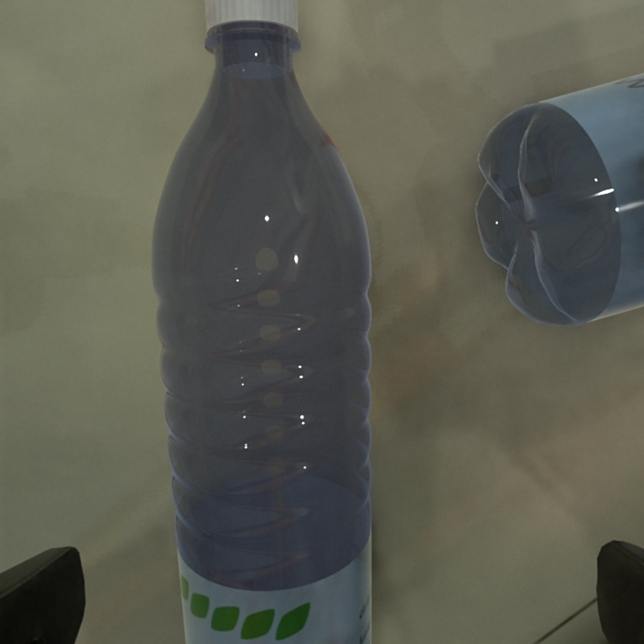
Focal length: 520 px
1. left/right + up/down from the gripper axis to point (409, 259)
right 0.036 meters, then up 0.030 meters
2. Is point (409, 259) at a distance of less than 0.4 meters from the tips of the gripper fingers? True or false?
true
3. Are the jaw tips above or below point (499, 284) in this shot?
below
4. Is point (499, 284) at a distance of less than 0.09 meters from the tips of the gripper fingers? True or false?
false
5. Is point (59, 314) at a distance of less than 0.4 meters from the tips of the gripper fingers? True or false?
true
